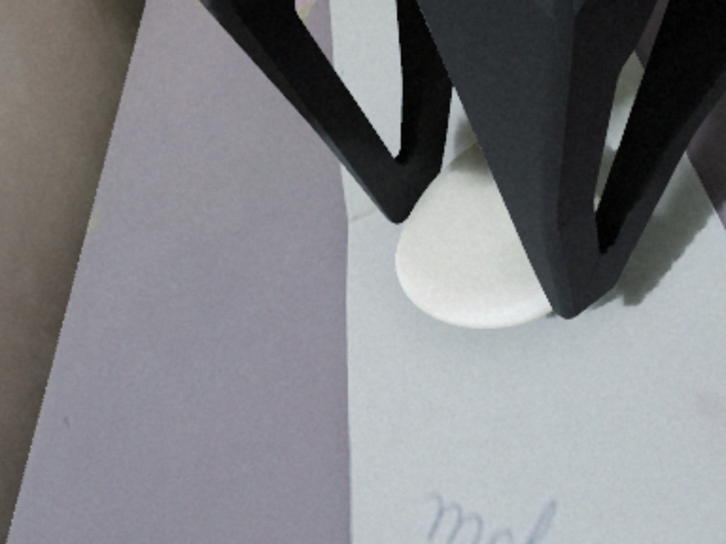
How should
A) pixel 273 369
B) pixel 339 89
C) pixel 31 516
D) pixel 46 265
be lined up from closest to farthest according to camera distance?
pixel 339 89 → pixel 273 369 → pixel 31 516 → pixel 46 265

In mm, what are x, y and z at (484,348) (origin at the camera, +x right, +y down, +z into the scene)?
(32, 20, 159)

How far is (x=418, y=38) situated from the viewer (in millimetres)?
138

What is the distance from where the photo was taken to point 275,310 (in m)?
0.215

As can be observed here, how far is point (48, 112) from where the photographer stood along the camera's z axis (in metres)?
0.438

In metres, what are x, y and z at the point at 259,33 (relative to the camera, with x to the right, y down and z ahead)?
(-0.020, -0.045, 0.113)

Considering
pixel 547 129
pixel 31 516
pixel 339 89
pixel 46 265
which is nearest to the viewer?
pixel 547 129

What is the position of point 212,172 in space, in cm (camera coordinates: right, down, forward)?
(-7.2, -4.7, 28.5)

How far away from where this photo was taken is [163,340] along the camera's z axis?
24.5 centimetres

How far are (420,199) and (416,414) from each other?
0.058m

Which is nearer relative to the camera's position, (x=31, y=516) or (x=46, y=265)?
(x=31, y=516)

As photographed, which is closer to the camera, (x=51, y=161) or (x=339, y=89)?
(x=339, y=89)

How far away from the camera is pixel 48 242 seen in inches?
15.70

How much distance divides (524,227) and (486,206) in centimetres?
4.4

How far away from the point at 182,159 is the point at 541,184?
10.35 inches

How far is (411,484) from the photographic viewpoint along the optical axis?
0.153 metres

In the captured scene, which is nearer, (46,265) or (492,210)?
(492,210)

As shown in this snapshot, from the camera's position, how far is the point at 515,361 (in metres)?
0.152

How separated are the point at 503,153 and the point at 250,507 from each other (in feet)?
0.475

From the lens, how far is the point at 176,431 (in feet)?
0.705

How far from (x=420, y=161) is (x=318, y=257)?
77mm

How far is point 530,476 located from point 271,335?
0.344ft

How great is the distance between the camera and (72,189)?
432 mm
